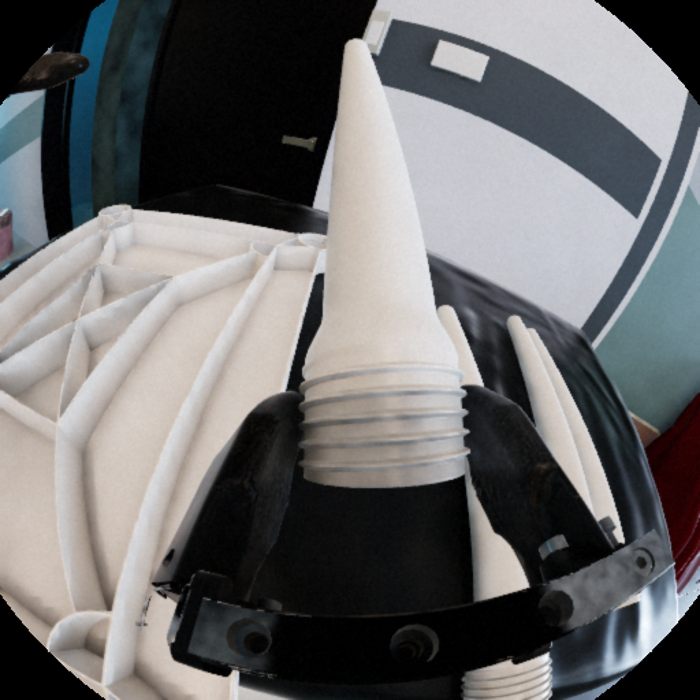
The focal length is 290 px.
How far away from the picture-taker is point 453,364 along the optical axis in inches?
3.17

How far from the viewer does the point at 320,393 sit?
0.254 ft

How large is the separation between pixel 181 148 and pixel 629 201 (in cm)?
149.8

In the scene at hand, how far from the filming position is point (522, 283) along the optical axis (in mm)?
675

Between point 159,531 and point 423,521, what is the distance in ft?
0.551

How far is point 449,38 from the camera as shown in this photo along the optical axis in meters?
0.373

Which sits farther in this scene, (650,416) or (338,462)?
(650,416)

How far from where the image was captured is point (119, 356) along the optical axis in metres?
0.170

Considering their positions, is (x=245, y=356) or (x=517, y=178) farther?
(x=517, y=178)

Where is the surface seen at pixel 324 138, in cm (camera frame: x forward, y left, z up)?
(61.6, 6.5, 54.0)

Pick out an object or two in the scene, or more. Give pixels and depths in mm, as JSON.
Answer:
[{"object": "white table leg", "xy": [375, 293], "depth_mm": 83}]

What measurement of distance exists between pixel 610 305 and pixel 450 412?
0.906 metres

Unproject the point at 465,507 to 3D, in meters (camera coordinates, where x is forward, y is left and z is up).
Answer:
(0.189, -0.088, -0.120)

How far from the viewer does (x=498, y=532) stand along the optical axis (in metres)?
0.061

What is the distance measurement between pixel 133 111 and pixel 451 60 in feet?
3.884

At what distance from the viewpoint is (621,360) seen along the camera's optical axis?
26.21 inches

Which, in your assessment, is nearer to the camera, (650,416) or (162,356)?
(162,356)

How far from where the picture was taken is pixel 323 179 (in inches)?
26.78
